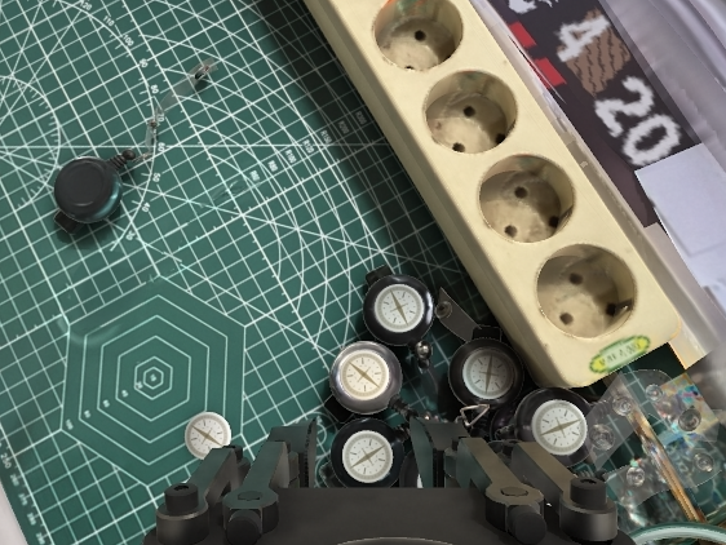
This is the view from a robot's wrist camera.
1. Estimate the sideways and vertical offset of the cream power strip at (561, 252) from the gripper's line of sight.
Right 0.084m and up 0.066m
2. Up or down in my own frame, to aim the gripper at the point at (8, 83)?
Up
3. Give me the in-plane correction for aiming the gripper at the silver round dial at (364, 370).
Right 0.002m and up 0.014m
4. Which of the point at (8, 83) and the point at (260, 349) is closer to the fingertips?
The point at (260, 349)
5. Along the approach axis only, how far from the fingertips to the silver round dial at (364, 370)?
0.038m
